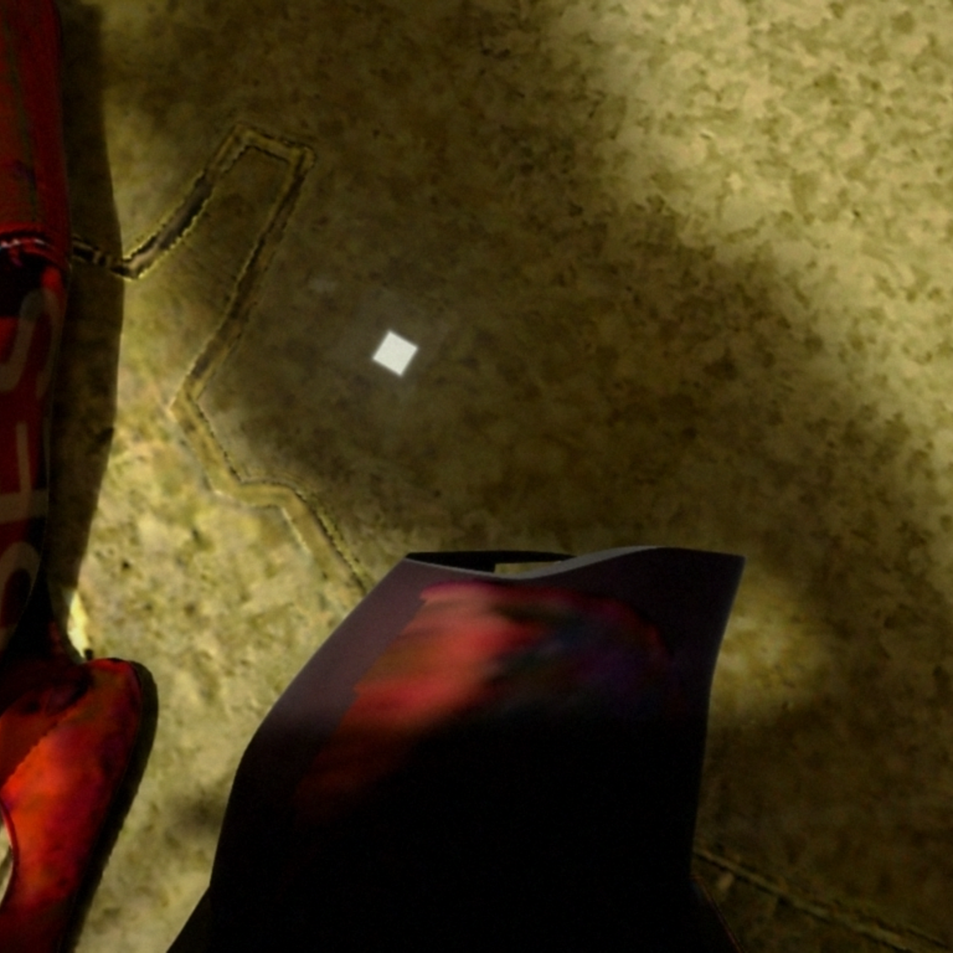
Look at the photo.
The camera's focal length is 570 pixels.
fingertips to pixel <313, 397> along approach axis ... 2.2 cm
remaining fingertip advance to pixel <252, 452> ... 2.2 cm
end effector lateral offset to pixel <252, 452> ... 6.1 cm left
move to pixel <844, 418> in tool frame ... 11.0 cm right; 11.4 cm up; 2.4 cm forward
gripper line to pixel <252, 452>, vertical (wrist cam) ... 10.4 cm up
pixel <313, 397> alignment move from the gripper axis ... 4.4 cm left; 12.0 cm up
